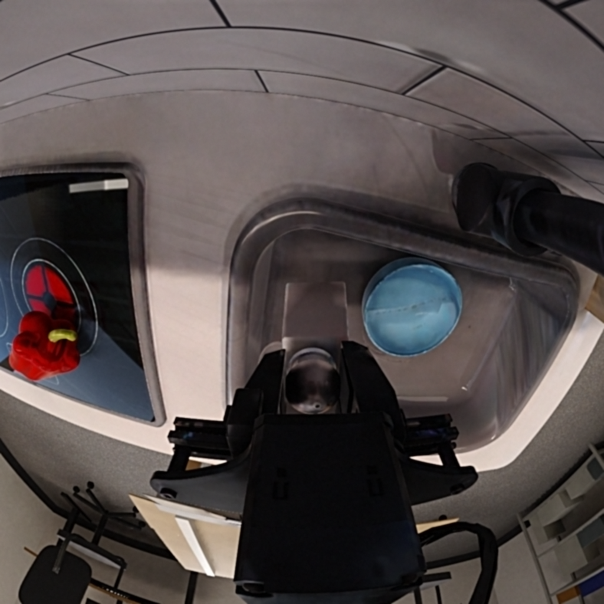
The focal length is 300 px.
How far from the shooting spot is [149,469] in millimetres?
1246

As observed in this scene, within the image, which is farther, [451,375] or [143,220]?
[451,375]

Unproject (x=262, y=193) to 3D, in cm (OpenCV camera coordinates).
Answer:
(-2.0, -5.4, 14.2)

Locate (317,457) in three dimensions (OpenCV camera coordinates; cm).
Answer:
(0.3, 2.8, 5.0)

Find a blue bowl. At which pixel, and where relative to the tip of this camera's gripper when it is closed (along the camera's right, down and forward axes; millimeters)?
[394, 309], offset (71, -27, 109)

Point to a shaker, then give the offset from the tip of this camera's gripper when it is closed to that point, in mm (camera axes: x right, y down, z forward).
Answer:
[312,351], offset (0, -11, 1)

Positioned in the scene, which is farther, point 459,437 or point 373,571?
point 459,437

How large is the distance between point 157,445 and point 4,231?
232 millimetres

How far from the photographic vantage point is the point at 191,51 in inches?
2.51

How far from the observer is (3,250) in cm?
14.8

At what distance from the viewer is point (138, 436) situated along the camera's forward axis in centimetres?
23.6

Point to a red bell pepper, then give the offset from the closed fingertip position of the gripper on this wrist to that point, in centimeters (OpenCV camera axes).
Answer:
(32, 348), offset (-17.7, -0.3, 0.4)

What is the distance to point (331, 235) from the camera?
0.705 feet

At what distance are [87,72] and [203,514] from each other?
42.0 centimetres

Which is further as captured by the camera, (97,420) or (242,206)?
(97,420)

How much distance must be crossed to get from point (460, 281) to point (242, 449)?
0.725ft

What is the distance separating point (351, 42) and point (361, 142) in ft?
0.26

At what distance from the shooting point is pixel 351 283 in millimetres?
232

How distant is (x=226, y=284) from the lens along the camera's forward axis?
0.542 ft

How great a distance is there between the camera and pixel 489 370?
25.2cm
